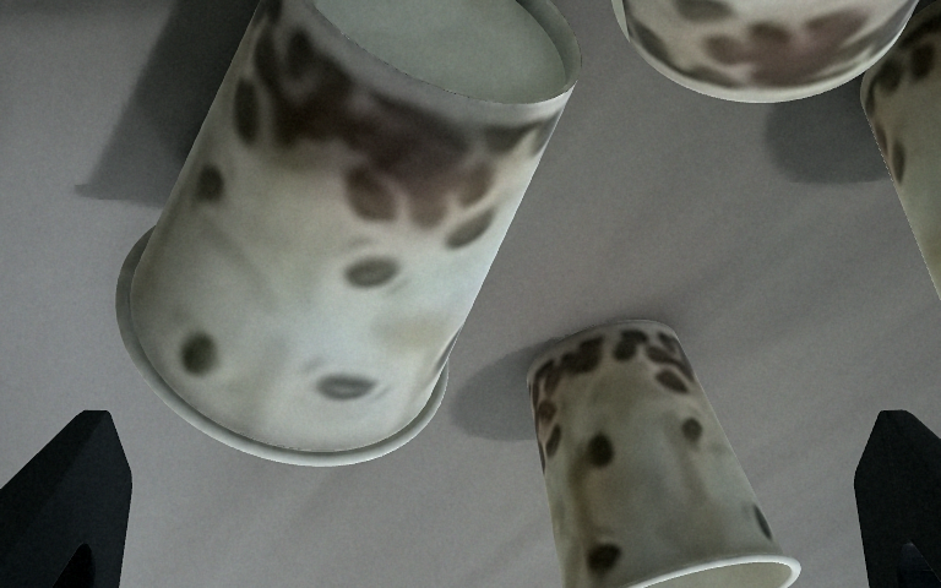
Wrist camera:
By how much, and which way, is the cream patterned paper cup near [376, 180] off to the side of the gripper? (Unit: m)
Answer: About 0.019 meters to the left.
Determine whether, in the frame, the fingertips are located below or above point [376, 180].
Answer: The fingertips appear below point [376, 180] in the frame.
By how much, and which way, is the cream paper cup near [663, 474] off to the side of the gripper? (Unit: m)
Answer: About 0.056 meters to the right.
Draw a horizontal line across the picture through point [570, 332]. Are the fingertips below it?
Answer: Yep.
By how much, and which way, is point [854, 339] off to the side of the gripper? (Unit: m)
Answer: About 0.148 meters to the right.
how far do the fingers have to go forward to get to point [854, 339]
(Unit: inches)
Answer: Roughly 8.4 inches ahead of the tips.
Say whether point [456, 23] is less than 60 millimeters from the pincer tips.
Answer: Nope.
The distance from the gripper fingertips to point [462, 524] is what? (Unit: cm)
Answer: About 38.5 centimeters.
